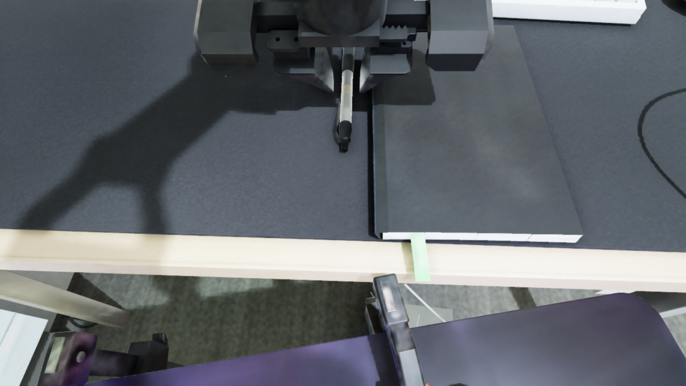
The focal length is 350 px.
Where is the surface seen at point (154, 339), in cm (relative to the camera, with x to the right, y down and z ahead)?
(-17.3, 13.4, 31.8)

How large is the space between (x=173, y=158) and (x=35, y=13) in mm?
288

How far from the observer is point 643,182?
0.857ft

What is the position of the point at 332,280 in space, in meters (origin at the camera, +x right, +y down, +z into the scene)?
(-0.008, 0.065, 0.257)

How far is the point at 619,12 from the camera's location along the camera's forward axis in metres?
0.337

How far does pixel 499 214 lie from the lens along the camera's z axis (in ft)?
0.768

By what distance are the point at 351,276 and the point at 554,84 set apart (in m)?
0.252

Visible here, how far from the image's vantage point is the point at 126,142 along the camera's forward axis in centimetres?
29.3

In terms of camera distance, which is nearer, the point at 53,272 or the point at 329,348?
the point at 329,348

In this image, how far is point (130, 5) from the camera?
15.35 inches

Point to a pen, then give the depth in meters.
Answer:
(344, 125), 0.283 meters

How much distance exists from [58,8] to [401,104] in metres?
0.407

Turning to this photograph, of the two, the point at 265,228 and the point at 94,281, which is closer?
the point at 265,228

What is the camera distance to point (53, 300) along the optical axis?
0.723 meters

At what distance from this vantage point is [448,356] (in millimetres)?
238

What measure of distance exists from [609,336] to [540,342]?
4.9 centimetres

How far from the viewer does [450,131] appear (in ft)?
0.887

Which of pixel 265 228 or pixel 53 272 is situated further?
pixel 53 272
